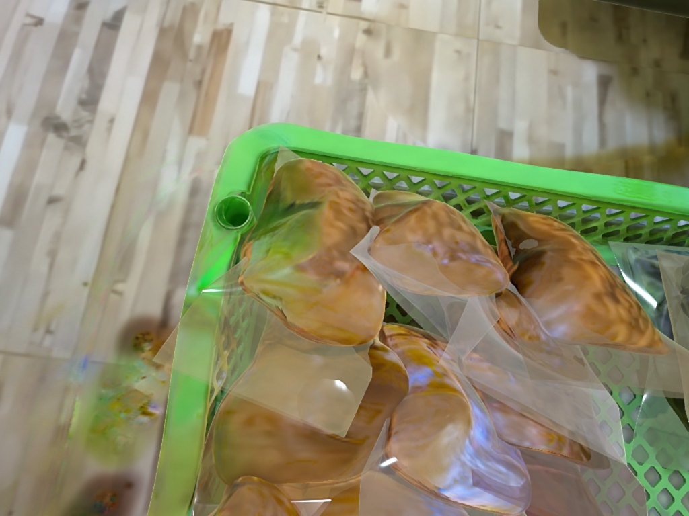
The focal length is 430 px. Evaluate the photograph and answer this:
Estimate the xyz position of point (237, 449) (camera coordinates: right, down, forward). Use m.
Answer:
(-0.072, 0.129, 0.292)

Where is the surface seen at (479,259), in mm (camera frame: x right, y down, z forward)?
(88, 1, 282)

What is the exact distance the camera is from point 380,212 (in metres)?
0.316

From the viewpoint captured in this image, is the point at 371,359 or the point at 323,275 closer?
the point at 323,275

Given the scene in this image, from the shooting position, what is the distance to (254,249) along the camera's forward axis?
0.293m

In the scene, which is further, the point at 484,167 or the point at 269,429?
the point at 484,167

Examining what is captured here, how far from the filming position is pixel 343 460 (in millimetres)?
284

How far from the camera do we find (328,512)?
28.1cm

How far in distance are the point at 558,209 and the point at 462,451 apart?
9.80 inches

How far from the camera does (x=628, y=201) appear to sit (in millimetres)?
387

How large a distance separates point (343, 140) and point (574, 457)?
297 mm

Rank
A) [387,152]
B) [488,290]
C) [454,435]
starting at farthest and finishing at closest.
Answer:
[387,152]
[488,290]
[454,435]

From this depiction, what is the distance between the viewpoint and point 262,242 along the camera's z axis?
292mm

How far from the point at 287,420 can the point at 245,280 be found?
0.103 meters

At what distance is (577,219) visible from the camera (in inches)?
16.29

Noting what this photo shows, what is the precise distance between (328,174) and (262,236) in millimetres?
76

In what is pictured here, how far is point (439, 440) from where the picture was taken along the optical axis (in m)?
0.262
